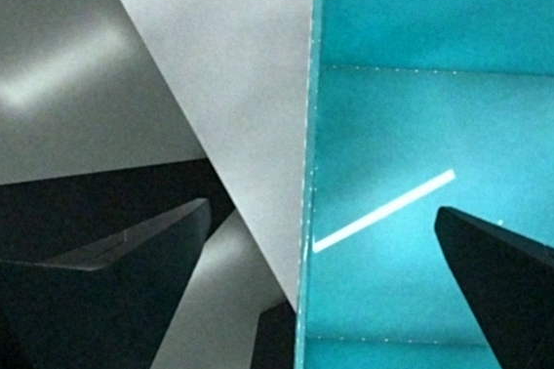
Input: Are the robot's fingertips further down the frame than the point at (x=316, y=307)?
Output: no
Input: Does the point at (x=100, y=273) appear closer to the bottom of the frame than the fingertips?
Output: yes
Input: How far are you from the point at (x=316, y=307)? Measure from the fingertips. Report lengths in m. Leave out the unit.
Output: 0.142
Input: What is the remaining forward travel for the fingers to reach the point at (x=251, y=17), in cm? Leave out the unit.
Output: 13.1
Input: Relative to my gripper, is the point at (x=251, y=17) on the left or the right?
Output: left
